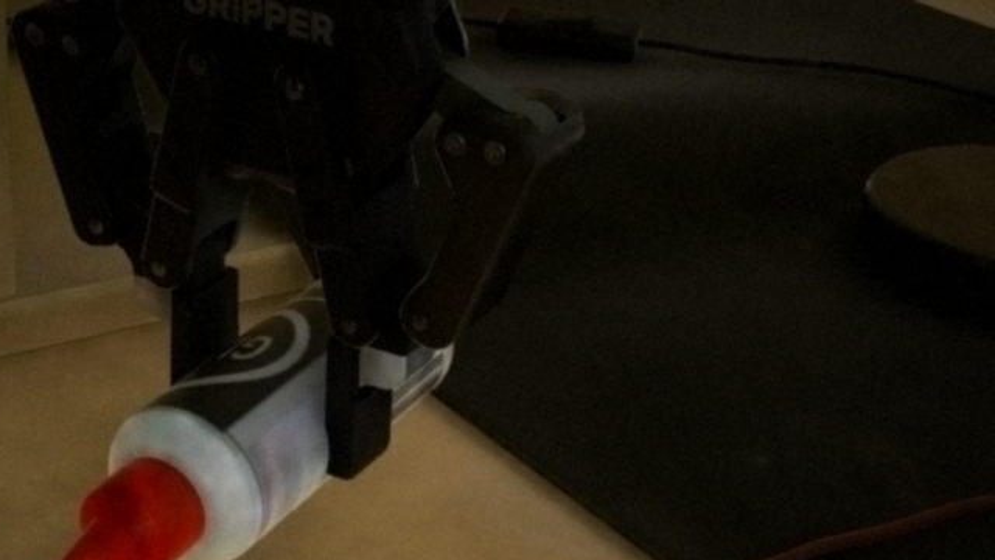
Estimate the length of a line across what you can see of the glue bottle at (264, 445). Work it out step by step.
Actual span ≈ 4.1 cm
Opposite edges: (203, 362), (304, 500)
Span in pixels = √((304 − 203)² + (500 − 362)²) = 171 px
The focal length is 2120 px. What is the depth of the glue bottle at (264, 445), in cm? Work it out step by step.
Depth = focal length × actual span ÷ span in pixels = 2120 × 4.1 ÷ 171 = 50.8 cm
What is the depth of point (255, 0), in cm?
46.3
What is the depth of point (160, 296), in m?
0.518
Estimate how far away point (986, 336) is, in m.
0.686
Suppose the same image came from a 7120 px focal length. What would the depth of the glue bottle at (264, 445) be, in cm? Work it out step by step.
Depth = focal length × actual span ÷ span in pixels = 7120 × 4.1 ÷ 171 = 170.7 cm
